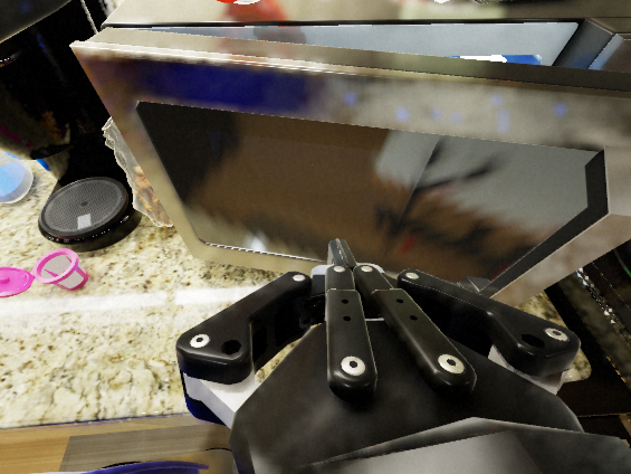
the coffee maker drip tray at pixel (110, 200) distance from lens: 41.5 cm
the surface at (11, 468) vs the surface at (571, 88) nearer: The surface at (571, 88)
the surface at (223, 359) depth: 7.5 cm
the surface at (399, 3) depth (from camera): 24.3 cm
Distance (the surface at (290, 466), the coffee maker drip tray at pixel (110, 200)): 49.2 cm
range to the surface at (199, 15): 21.1 cm
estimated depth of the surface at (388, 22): 22.0 cm
